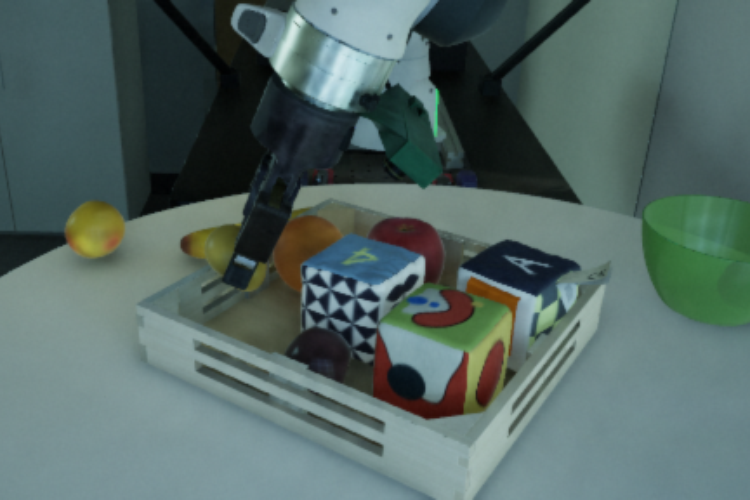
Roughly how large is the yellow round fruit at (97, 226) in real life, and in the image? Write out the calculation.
Physical size ≈ 6.0 cm
Endpoints: (73, 251), (116, 209)
Size in pixels = sqrt((116 - 73)^2 + (251 - 209)^2) = 60 px
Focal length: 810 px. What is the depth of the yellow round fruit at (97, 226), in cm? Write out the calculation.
Distance from the camera = focal length * physical size / size in pixels = 810 * 6.0 / 60 = 81.0 cm
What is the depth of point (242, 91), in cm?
167.3
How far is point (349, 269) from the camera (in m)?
0.65
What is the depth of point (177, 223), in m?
0.93
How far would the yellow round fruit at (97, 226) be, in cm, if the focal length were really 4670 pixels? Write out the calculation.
Distance from the camera = focal length * physical size / size in pixels = 4670 * 6.0 / 60 = 467.0 cm
